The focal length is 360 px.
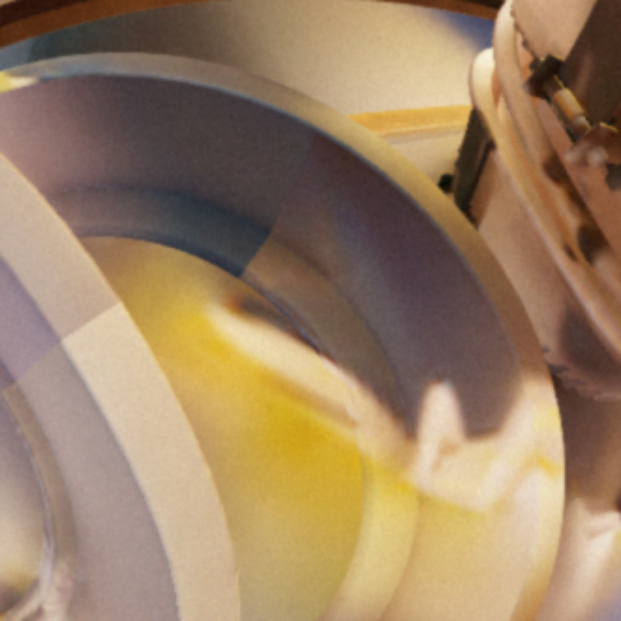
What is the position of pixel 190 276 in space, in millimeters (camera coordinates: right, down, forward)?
(-30, -8, 86)

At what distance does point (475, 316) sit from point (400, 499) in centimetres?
5.0

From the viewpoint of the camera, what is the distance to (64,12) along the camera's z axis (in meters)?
0.166

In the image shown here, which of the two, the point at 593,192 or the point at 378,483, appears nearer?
the point at 378,483

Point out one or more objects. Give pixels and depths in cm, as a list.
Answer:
- round tapered container (606, 59): 3.8 cm

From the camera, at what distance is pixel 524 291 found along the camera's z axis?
100 mm

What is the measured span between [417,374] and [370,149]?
5.2 centimetres

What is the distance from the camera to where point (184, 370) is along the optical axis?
80mm

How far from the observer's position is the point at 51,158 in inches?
2.71

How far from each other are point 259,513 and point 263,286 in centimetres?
5.5

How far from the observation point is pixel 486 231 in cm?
10.9

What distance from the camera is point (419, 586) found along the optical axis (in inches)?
2.76

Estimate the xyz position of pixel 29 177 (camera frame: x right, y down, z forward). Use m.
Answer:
(-0.074, -0.032, 0.070)

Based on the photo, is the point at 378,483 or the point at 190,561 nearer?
the point at 190,561

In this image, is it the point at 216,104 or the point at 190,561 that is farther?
the point at 216,104

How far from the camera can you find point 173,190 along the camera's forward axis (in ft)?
0.286

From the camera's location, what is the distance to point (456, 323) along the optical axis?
72 mm

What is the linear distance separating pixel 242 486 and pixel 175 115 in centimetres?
8.5
